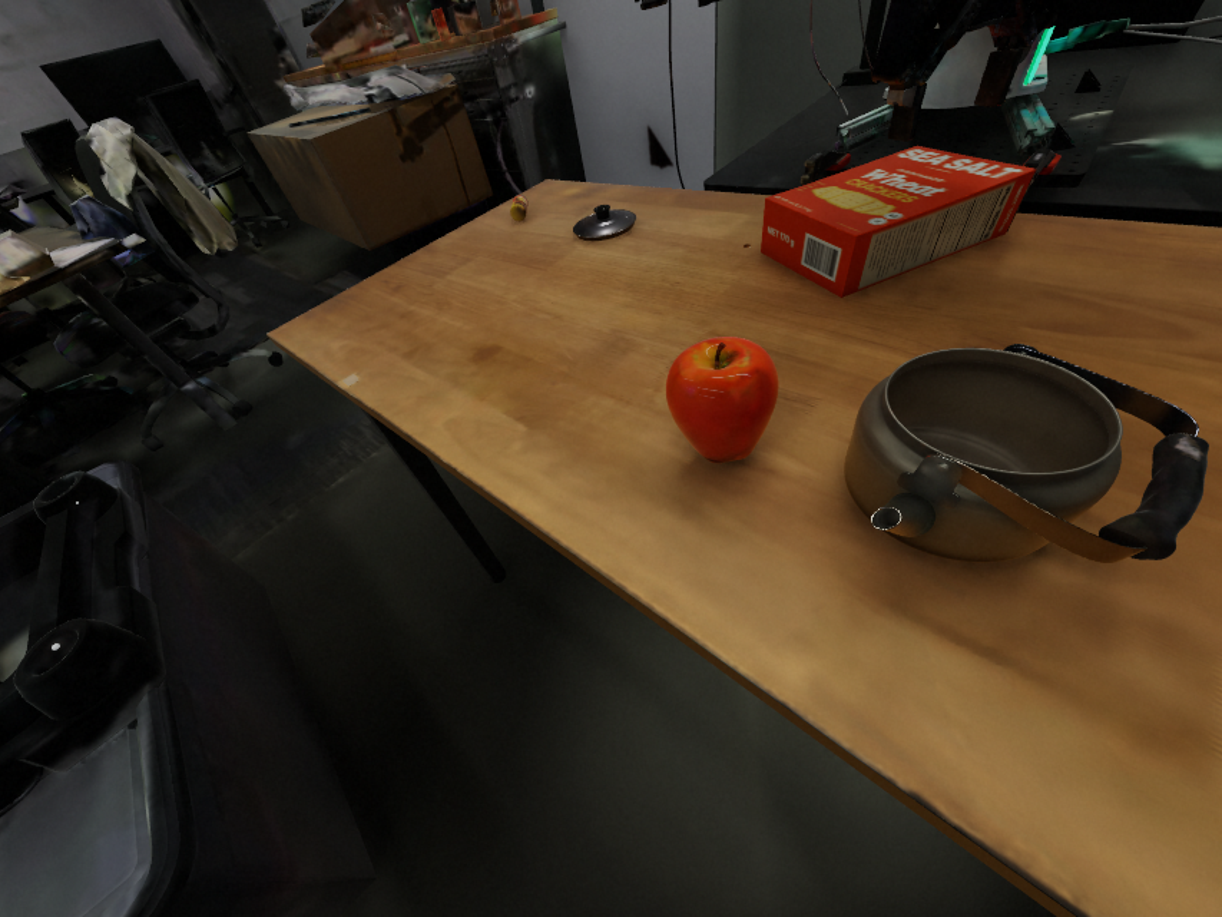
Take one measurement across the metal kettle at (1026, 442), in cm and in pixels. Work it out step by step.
Real size ≈ 11.7 cm
Edges: (1026, 345), (1026, 554)
Apparent size = 554 - 345 = 209 px
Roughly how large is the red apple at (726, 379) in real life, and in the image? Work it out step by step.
Real size ≈ 7.9 cm
Edges: (693, 447), (747, 339)
Apparent size = √((747 - 693)² + (447 - 339)²) = 121 px
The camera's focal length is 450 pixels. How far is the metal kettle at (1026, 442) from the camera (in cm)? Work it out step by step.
Distance = focal length × real size / apparent size = 450 × 11.7 / 209 = 25.2 cm
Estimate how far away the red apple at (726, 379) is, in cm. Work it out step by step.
Distance = focal length × real size / apparent size = 450 × 7.9 / 121 = 29.4 cm
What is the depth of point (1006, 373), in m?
0.27
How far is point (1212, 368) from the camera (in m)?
0.31
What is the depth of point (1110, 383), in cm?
23.5
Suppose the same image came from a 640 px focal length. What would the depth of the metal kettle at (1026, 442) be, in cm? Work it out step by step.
Distance = focal length × real size / apparent size = 640 × 11.7 / 209 = 35.8 cm
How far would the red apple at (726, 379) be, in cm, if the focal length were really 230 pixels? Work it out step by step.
Distance = focal length × real size / apparent size = 230 × 7.9 / 121 = 15.0 cm
